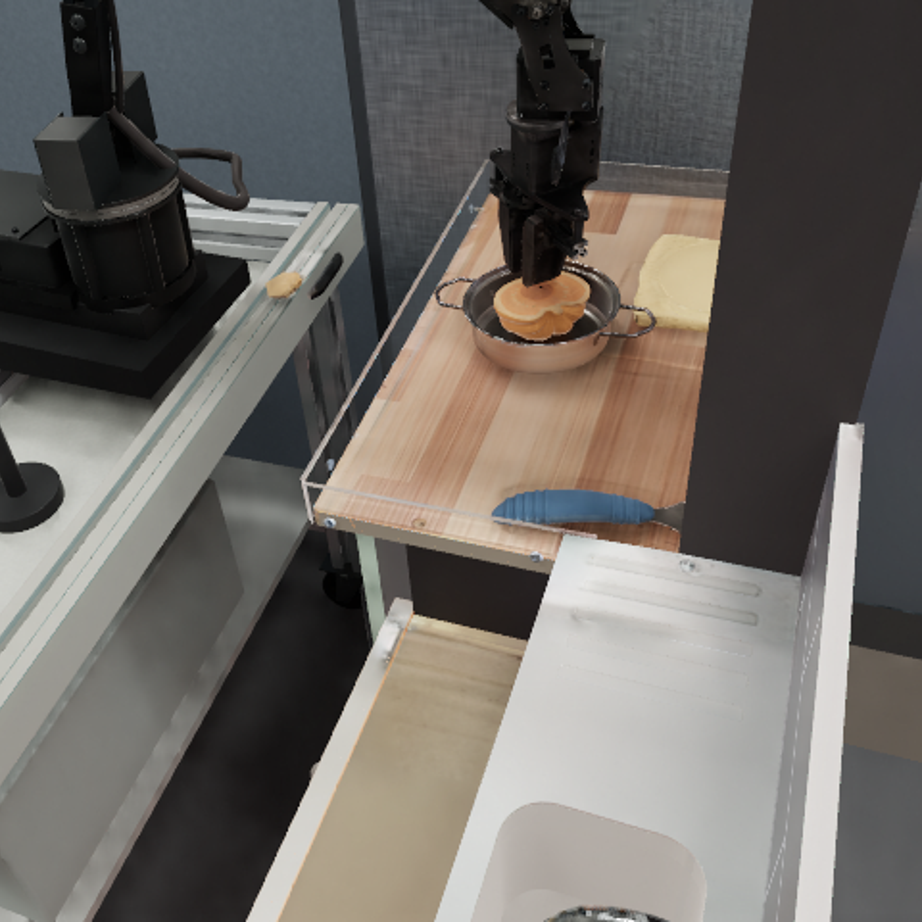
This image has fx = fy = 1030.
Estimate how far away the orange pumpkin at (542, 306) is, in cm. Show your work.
Real span ≈ 5.7 cm
Endpoints: (497, 313), (587, 300)
Apparent span = sqrt((587 - 497)^2 + (313 - 300)^2) = 91 px
Distance = focal length * real span / apparent span = 1030 * 5.7 / 91 = 64.5 cm
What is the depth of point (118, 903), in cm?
98.4
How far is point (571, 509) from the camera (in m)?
0.55
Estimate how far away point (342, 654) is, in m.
1.17
